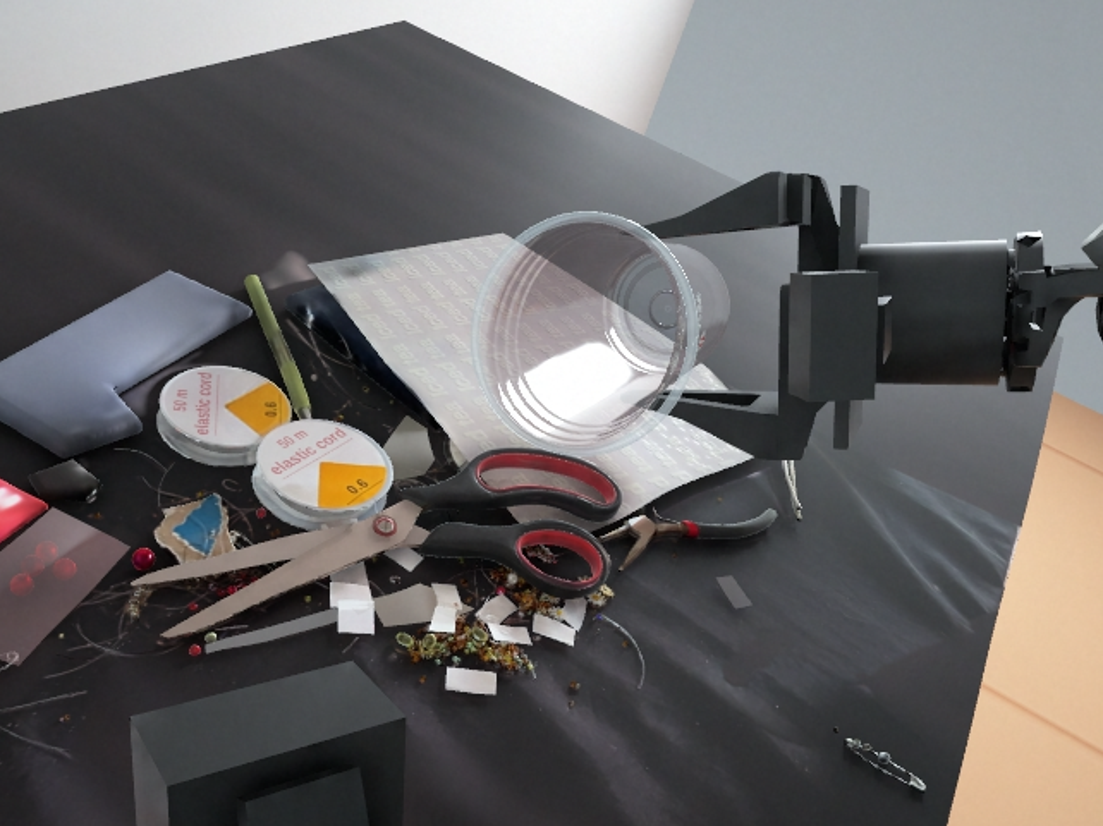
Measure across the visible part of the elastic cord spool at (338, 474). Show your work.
Real size ≈ 6.6 cm
Edge pixels: (252, 474), (393, 474)
Size in pixels = 393 - 252 = 141 px
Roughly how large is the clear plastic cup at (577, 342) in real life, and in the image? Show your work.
Real size ≈ 9.1 cm
Edge pixels: (513, 431), (654, 236)
Size in pixels = √((654 - 513)² + (431 - 236)²) = 241 px
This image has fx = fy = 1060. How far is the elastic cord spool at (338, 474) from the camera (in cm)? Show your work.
Distance = focal length · real size / size in pixels = 1060 · 6.6 / 141 = 49.6 cm
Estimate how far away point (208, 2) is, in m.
1.099
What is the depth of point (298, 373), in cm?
55.7
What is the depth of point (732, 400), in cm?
48.2
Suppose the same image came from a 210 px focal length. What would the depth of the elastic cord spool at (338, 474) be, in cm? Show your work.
Distance = focal length · real size / size in pixels = 210 · 6.6 / 141 = 9.8 cm
